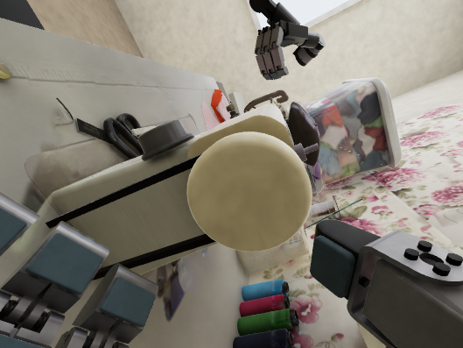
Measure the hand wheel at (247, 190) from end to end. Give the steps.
Physical size ≈ 7.4 cm
Edges: (206, 149), (293, 236)
Apparent size = √((293 − 206)² + (236 − 149)²) = 123 px
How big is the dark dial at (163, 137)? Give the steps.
Physical size ≈ 3.9 cm
Edges: (141, 148), (184, 128)
Apparent size = √((184 − 141)² + (148 − 128)²) = 47 px
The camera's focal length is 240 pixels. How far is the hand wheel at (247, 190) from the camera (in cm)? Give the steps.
Depth = focal length × physical size / apparent size = 240 × 7.4 / 123 = 14.4 cm
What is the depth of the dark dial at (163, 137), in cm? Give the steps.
Depth = focal length × physical size / apparent size = 240 × 3.9 / 47 = 19.9 cm
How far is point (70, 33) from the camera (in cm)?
138.8
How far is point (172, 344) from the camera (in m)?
0.30
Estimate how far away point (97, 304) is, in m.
0.10
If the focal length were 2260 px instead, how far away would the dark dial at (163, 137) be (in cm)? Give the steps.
Depth = focal length × physical size / apparent size = 2260 × 3.9 / 47 = 187.5 cm
